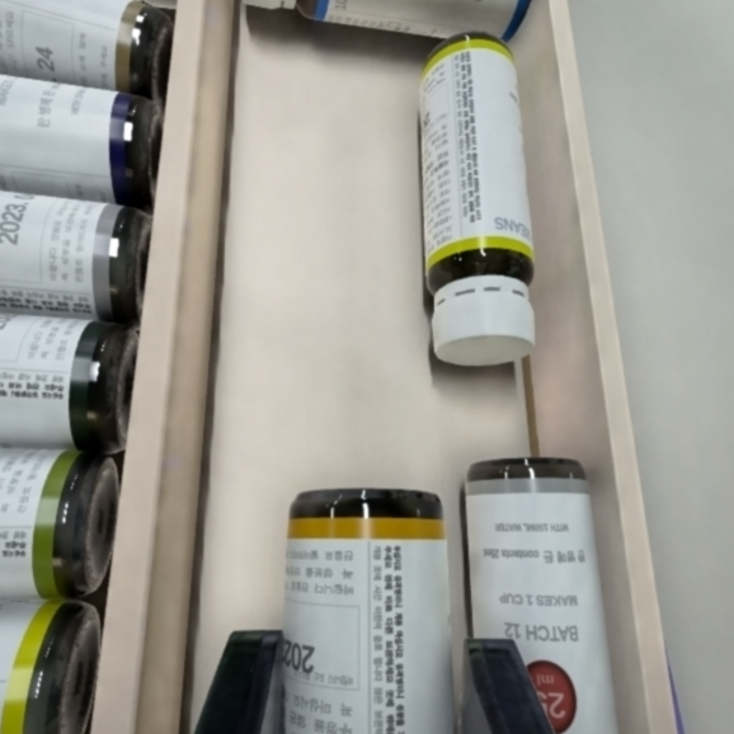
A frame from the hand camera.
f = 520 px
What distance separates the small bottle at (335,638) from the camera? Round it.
6cm
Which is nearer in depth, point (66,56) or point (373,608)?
Point (373,608)
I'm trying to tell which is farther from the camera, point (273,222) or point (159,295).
Point (273,222)
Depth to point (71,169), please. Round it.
10cm
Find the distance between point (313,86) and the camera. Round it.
14cm
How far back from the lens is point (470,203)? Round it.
11cm
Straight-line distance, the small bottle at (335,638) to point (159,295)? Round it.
6cm
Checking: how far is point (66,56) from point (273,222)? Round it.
5cm
